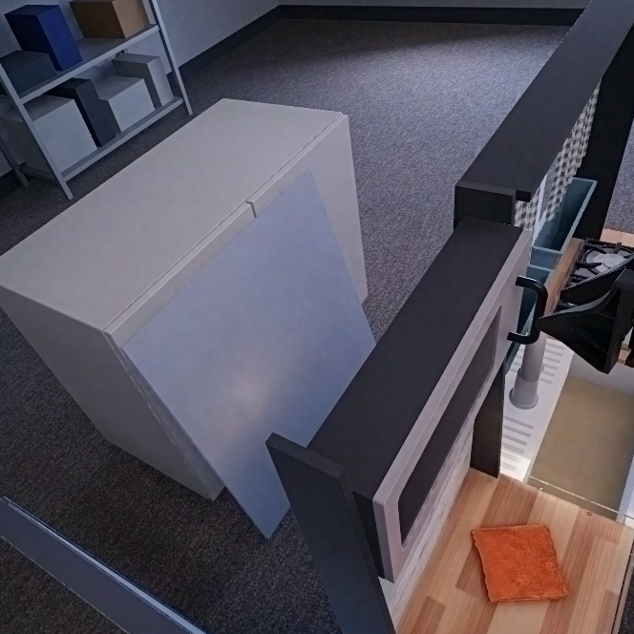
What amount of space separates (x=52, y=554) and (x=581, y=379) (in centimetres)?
97.8

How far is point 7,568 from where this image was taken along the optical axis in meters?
1.448

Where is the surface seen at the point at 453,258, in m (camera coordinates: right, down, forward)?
(0.131, -0.056, 0.517)

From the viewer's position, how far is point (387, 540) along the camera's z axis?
39.3 cm

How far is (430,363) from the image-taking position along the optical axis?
1.413ft

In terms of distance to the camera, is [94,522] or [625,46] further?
[94,522]

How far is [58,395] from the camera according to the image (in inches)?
74.02

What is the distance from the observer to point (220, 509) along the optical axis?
1.479 m

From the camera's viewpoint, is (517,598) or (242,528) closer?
(517,598)

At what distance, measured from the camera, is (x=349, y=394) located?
0.420 meters

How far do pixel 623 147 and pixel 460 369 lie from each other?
0.889 metres

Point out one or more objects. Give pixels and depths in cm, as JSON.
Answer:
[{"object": "microwave door", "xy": [422, 467], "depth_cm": 43.3}, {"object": "folded orange cloth", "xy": [535, 574], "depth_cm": 75.3}]

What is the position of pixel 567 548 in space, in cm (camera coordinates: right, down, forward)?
(36.6, 33.8, 77.7)

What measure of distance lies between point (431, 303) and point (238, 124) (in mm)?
1221

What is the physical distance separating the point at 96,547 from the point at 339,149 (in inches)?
50.51

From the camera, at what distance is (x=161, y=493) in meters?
1.543

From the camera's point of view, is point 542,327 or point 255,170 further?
point 255,170

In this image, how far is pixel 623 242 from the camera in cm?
122.2
